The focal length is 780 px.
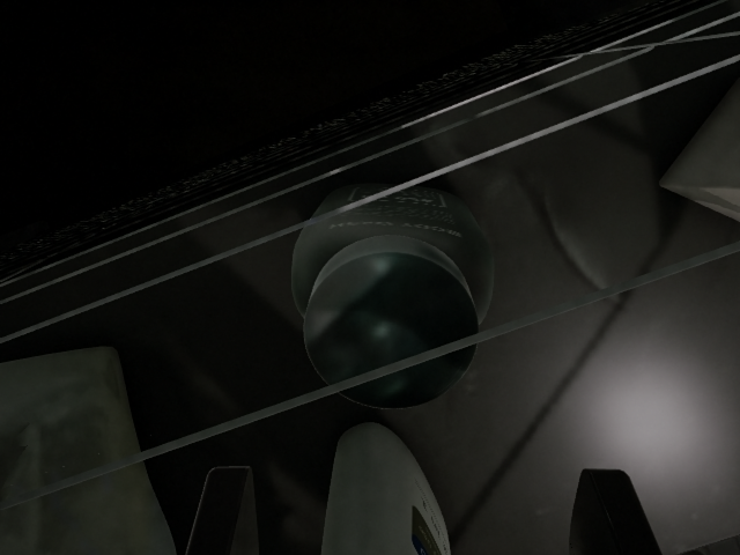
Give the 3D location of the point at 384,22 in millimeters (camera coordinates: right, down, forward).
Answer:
(22, -396, 1217)

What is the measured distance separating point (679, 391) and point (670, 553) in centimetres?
7.3

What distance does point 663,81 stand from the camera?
28.3 cm

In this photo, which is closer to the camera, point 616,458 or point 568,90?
point 568,90

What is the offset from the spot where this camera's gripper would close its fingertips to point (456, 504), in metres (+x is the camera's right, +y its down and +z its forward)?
(0.028, 0.057, 0.191)

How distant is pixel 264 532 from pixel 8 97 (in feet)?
3.78

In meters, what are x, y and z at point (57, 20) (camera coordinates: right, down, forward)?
(-0.493, -0.406, 1.237)

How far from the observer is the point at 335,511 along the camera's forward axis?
0.26 meters

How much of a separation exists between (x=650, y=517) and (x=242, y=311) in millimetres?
188

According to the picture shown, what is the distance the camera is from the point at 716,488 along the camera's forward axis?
0.32 metres

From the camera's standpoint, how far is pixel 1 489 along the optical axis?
0.723 feet

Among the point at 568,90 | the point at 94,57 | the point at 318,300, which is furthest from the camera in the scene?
the point at 94,57

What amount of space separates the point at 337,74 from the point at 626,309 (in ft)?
3.29

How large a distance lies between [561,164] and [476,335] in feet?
0.86

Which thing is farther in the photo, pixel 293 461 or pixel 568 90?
pixel 293 461

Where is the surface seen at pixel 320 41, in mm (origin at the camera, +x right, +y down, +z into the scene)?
(-77, -370, 1228)

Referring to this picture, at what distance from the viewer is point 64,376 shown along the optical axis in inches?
11.16

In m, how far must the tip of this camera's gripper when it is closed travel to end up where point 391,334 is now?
0.04

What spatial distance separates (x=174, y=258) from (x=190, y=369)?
46mm

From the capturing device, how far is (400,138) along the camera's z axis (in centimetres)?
29.2

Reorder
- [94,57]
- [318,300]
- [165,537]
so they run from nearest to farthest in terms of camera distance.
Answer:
[318,300], [165,537], [94,57]

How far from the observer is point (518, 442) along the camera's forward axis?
1.049 feet

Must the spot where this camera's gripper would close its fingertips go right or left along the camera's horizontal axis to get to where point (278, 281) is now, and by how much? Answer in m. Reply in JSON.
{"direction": "left", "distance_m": 0.044}

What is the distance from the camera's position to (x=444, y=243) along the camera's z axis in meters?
0.20

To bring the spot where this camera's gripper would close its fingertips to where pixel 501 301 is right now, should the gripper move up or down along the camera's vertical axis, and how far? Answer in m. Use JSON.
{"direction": "up", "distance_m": 0.029}

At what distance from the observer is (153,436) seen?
0.33m

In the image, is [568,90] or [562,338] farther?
[562,338]
